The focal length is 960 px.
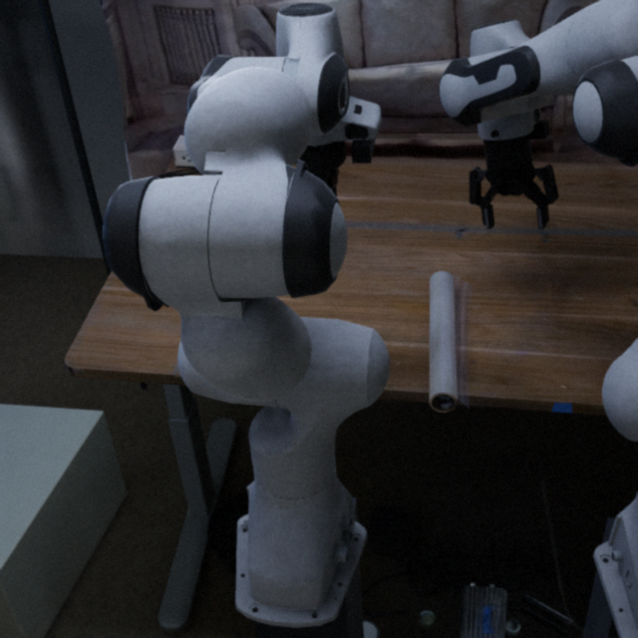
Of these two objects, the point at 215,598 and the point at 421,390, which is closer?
the point at 421,390

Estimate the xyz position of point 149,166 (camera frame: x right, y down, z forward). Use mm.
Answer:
(-397, -355, 2247)

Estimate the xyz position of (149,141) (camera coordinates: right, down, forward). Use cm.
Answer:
(-39.0, -40.8, 220.6)

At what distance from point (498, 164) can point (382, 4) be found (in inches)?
22.26

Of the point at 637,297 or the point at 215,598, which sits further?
the point at 215,598

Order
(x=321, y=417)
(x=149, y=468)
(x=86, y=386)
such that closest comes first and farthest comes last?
1. (x=321, y=417)
2. (x=149, y=468)
3. (x=86, y=386)

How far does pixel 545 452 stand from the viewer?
2608mm

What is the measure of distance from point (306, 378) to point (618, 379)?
34.8 centimetres

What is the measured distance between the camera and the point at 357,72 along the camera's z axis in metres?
1.995

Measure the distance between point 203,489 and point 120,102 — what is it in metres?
1.293

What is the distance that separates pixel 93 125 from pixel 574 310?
1.886 meters

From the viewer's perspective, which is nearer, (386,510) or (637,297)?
(637,297)

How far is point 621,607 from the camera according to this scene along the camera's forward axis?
1.246 meters

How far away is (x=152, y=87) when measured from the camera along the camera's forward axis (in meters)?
2.130

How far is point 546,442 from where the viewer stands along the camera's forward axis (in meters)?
2.635

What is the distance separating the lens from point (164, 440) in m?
2.726

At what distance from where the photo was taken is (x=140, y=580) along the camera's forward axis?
93.31 inches

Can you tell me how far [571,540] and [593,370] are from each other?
3.052 feet

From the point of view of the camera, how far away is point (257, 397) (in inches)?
38.41

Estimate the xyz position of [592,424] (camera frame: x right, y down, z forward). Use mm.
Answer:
(761, 292, 2676)

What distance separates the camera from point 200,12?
77.30 inches

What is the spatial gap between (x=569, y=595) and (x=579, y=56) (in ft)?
4.907

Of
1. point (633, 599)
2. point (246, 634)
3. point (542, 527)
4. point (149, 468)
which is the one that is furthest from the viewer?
point (149, 468)
